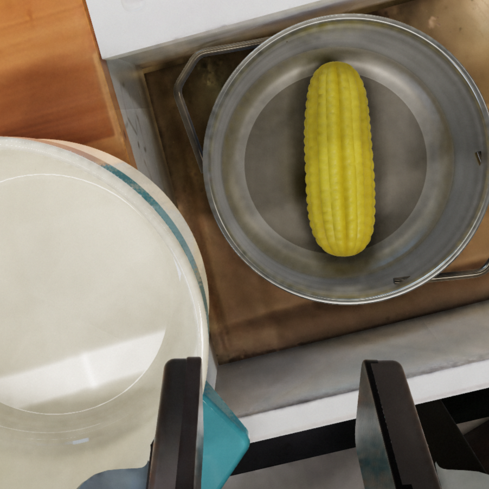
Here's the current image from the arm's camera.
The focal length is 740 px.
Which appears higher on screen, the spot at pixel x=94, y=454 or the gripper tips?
the gripper tips

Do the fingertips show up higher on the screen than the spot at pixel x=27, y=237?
no

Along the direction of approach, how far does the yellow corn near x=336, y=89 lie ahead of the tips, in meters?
0.211 meters

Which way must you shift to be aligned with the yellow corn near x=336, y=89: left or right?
right

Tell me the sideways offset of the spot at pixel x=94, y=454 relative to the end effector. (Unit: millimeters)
left 59 millimeters

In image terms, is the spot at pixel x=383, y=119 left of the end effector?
no

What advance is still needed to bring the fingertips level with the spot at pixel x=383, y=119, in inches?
9.1 inches

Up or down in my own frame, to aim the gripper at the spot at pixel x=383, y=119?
down

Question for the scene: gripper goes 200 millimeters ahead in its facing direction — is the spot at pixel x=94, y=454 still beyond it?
no

